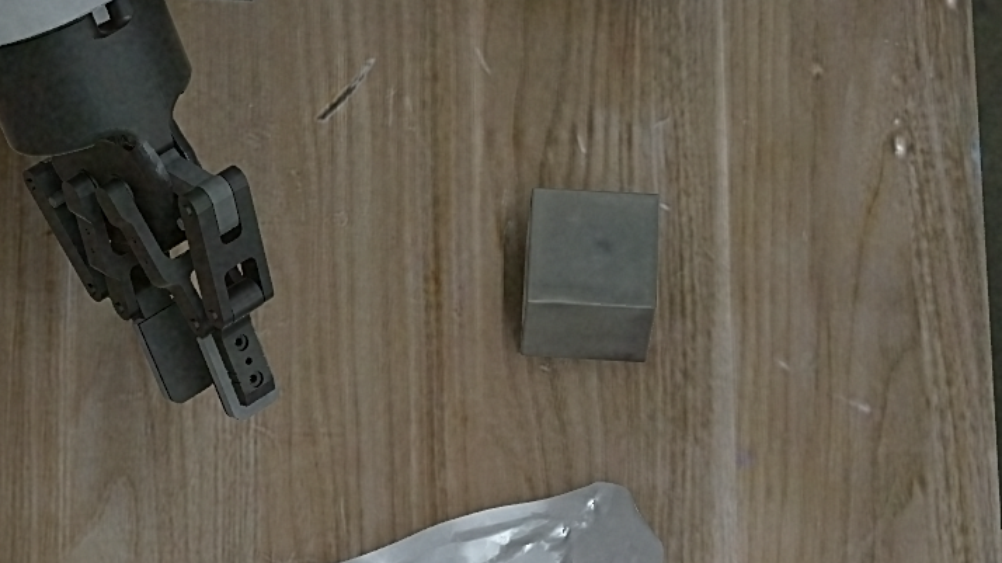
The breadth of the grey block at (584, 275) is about 0.05 metres.
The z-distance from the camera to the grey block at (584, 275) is 1.51 metres.
